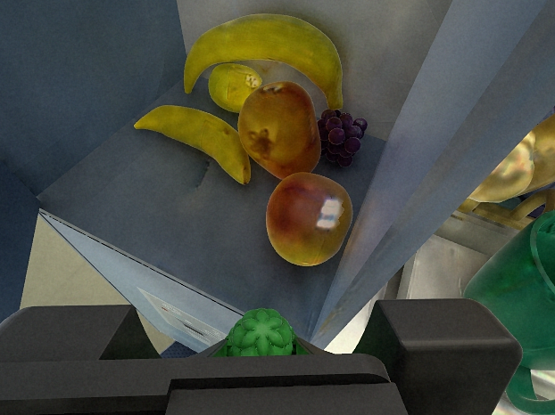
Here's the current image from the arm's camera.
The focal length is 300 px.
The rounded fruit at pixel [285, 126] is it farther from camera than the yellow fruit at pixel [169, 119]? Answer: nope
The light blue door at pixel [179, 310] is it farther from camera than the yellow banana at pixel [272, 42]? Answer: yep
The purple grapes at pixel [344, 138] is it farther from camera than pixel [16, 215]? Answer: yep
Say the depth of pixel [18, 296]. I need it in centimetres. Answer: approximately 20.9 cm
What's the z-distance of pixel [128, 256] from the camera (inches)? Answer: approximately 9.8 in
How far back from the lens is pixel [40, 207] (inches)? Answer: approximately 10.2 in
